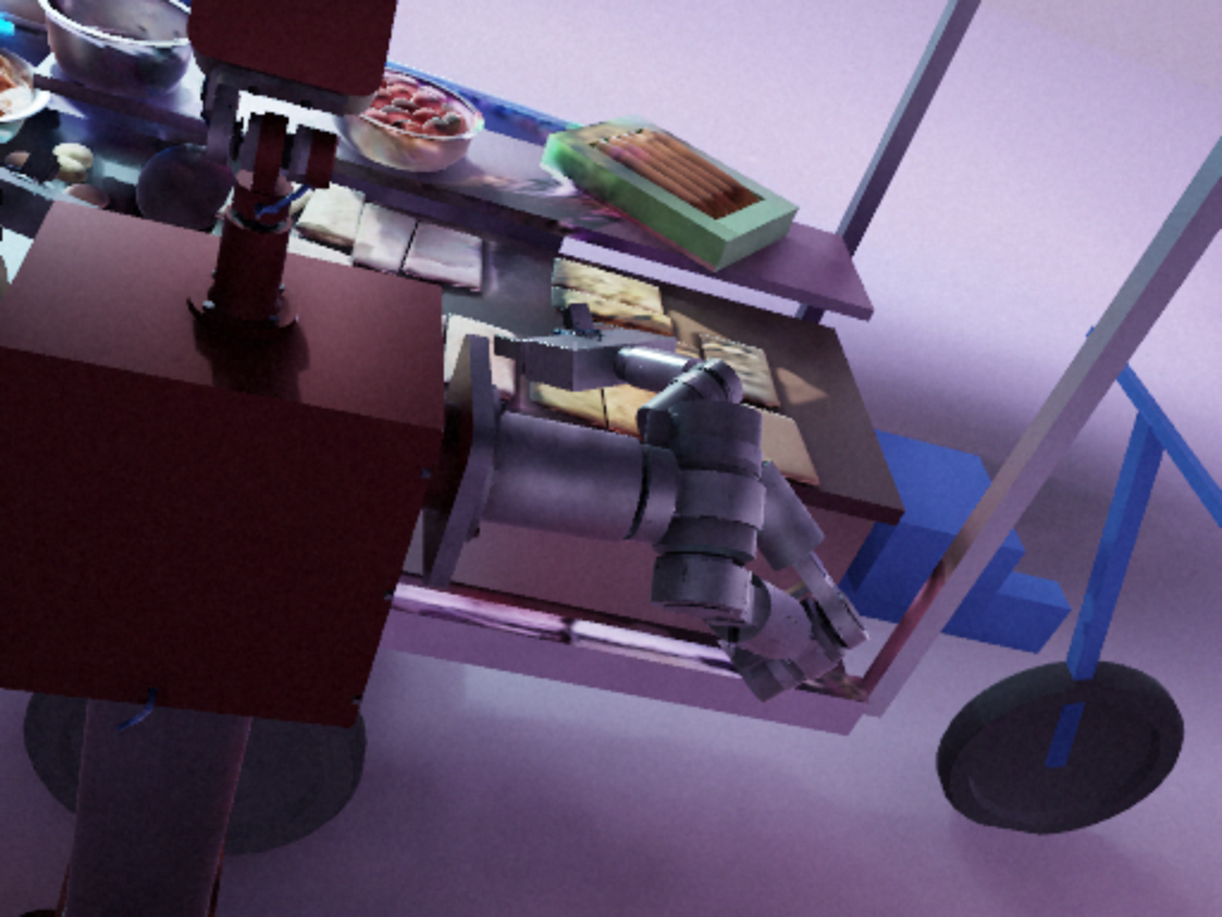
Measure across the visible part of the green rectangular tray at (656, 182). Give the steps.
Actual size ≈ 41.0 cm
Edges: (567, 131), (767, 245)
Apparent size = √((767 − 567)² + (245 − 131)²) = 230 px
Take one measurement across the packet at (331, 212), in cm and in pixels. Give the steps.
Actual size ≈ 8.1 cm
Edges: (305, 206), (359, 220)
Apparent size = √((359 − 305)² + (220 − 206)²) = 56 px
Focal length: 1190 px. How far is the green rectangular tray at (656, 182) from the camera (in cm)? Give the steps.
Depth = focal length × actual size / apparent size = 1190 × 41.0 / 230 = 212.1 cm
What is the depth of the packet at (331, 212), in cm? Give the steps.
Depth = focal length × actual size / apparent size = 1190 × 8.1 / 56 = 172.1 cm
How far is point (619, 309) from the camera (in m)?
1.868
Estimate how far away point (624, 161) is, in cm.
208.4
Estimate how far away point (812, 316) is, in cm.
243.1
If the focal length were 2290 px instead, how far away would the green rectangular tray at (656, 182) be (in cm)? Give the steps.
Depth = focal length × actual size / apparent size = 2290 × 41.0 / 230 = 408.2 cm
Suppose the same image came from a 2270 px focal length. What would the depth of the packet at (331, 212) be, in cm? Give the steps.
Depth = focal length × actual size / apparent size = 2270 × 8.1 / 56 = 328.3 cm
